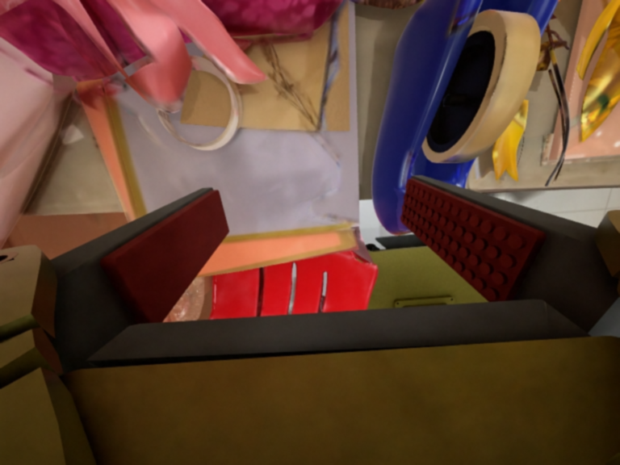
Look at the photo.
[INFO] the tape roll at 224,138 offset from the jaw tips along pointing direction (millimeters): 132
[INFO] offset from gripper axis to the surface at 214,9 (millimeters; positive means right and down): -74, -120
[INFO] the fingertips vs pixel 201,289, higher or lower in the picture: higher
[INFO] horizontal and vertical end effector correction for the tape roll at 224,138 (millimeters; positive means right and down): -87, -26
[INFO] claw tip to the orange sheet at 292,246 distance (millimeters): 161
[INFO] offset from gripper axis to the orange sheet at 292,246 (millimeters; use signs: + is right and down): -20, 103
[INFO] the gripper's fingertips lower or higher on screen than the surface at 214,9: lower
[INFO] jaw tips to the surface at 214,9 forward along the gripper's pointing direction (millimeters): 121
